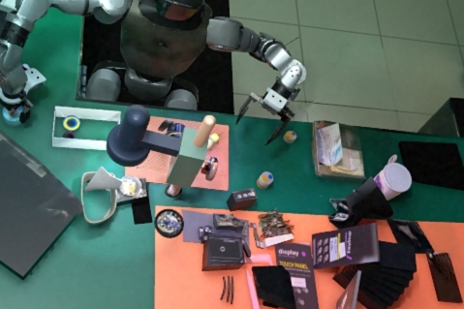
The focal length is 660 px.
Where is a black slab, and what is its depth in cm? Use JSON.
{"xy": [275, 290], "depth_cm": 152.2}
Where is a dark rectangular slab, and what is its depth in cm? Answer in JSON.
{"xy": [438, 265], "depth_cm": 168.3}
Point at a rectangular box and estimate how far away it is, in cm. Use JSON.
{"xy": [346, 169], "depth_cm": 175.5}
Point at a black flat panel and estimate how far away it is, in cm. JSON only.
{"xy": [418, 154], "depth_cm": 184.9}
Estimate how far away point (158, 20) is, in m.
1.531
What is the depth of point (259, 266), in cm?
154.3
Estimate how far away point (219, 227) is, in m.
1.597
